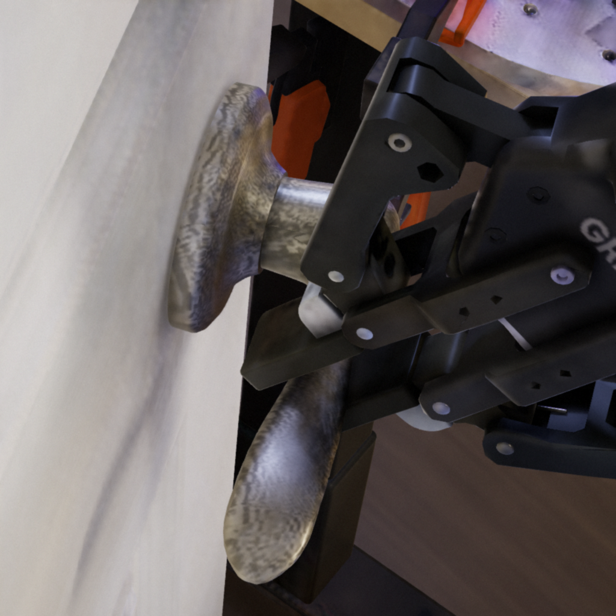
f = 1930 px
Which is farther out, the spot at column 218, row 166 or the spot at column 302, row 610?
[A] the spot at column 302, row 610 [B] the spot at column 218, row 166
A

How far is the spot at column 372, row 341 away from the spot at column 326, row 464?
[A] 51 millimetres [B] 32 millimetres [C] 20 millimetres [D] 12 millimetres
B

Between the spot at column 52, row 390 and the spot at column 372, row 341, which is further from where the shot was taken?
[A] the spot at column 372, row 341 [B] the spot at column 52, row 390
A

How far into the scene is the spot at column 128, row 277, counting from the camera?
[A] 853 millimetres [B] 439 millimetres
B

Can you measure the spot at column 128, row 277 to the spot at column 302, row 610?
[A] 982 millimetres [B] 1616 millimetres
A

How far is the spot at column 326, row 464 from where the picture was taken?
[A] 868 millimetres [B] 246 millimetres [C] 462 millimetres
C

